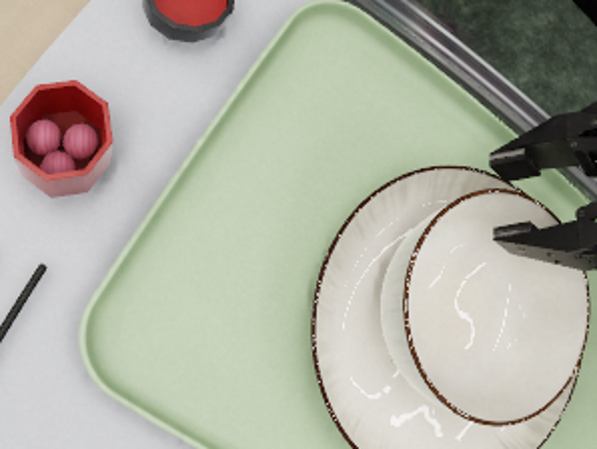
depth from camera for the white bowl at (x=485, y=329) approx. 34.2 cm
Need to know the nearer one: the surface at (x=283, y=125) or the surface at (x=535, y=255). the surface at (x=535, y=255)
Under 22 cm from the camera, the surface at (x=513, y=261)? no
distance from camera to the surface at (x=365, y=25)? approx. 36.7 cm
